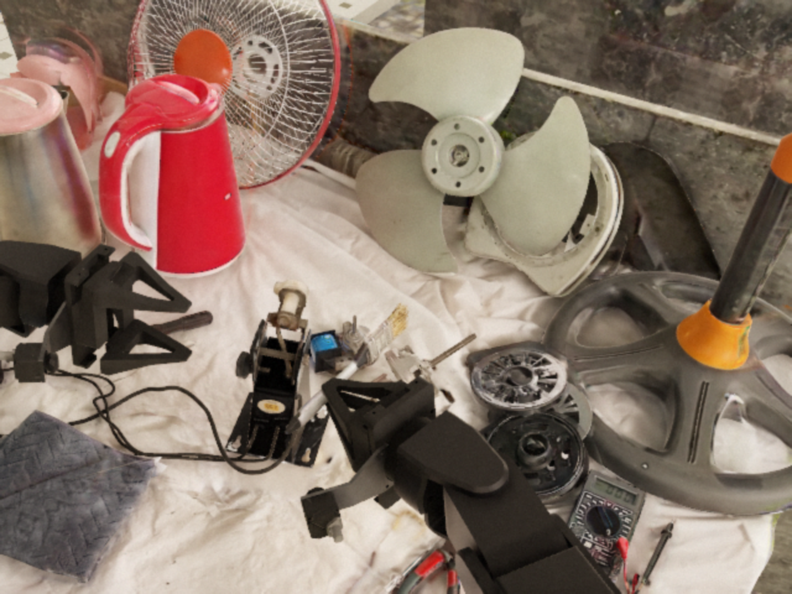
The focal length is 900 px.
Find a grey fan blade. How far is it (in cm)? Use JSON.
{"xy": [436, 77], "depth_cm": 129.3}
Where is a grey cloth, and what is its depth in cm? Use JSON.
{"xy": [48, 510], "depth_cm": 96.4}
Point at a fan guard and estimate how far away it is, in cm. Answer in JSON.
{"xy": [210, 51], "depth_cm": 131.7}
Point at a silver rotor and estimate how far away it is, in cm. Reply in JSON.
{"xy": [394, 355], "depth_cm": 109.1}
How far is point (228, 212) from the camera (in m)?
1.262
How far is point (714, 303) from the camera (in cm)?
110.6
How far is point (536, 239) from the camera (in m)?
1.298
